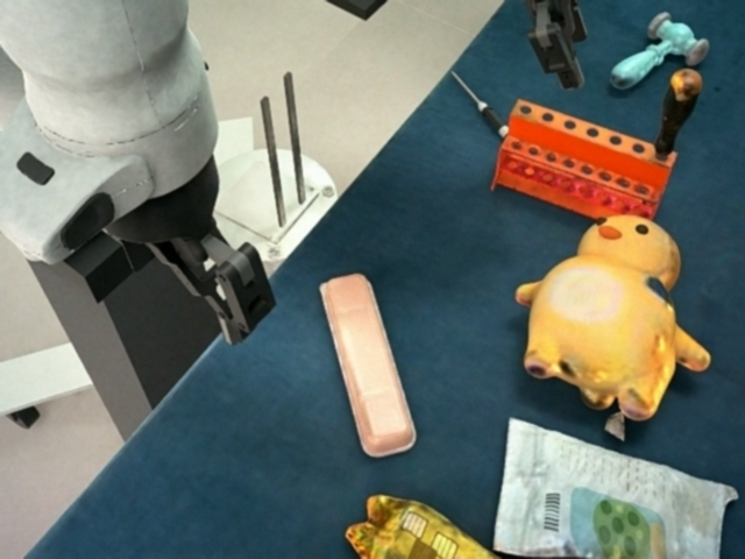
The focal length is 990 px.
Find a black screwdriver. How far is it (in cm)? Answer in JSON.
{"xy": [688, 93], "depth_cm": 90.7}
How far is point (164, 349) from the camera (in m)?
1.235
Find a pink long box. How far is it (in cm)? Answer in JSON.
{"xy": [366, 363], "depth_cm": 95.0}
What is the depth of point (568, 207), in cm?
107.8
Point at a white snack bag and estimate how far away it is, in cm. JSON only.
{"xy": [554, 475], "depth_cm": 87.6}
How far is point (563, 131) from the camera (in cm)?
102.2
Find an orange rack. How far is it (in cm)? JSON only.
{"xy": [554, 185], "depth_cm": 106.5}
